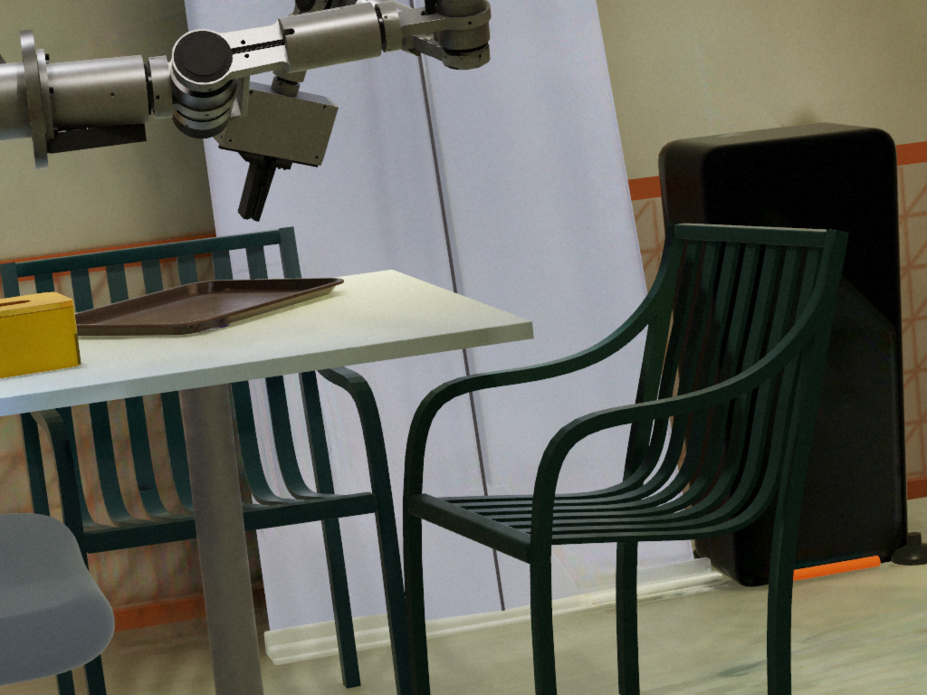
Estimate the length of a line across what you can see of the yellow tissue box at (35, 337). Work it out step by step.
Actual span ≈ 8.2 cm
Opposite edges: (32, 312), (41, 371)
Span in the image = sqrt((41 - 32)^2 + (371 - 312)^2) = 60 px
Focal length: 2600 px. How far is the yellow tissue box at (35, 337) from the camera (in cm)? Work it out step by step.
Distance = focal length * actual span / span in the image = 2600 * 8.2 / 60 = 355.3 cm
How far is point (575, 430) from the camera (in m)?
3.594
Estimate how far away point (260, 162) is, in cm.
338.5
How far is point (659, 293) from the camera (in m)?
4.187
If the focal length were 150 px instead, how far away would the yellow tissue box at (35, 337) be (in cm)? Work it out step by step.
Distance = focal length * actual span / span in the image = 150 * 8.2 / 60 = 20.5 cm
